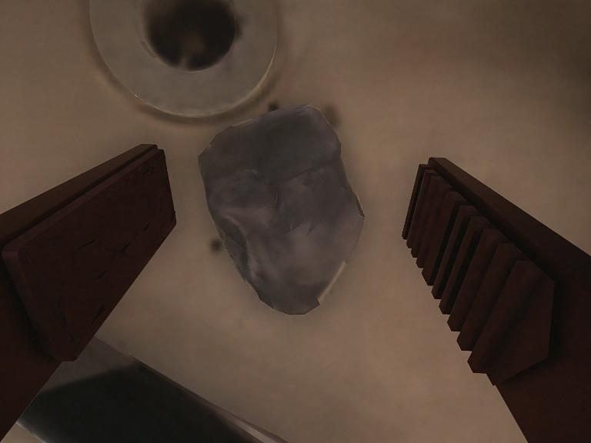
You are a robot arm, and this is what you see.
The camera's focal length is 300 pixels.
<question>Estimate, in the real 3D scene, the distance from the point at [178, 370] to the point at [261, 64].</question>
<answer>About 9.7 cm</answer>
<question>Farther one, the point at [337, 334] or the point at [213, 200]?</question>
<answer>The point at [337, 334]</answer>
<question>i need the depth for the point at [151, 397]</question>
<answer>About 7.6 cm</answer>
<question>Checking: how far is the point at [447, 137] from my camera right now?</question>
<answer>About 10.3 cm</answer>
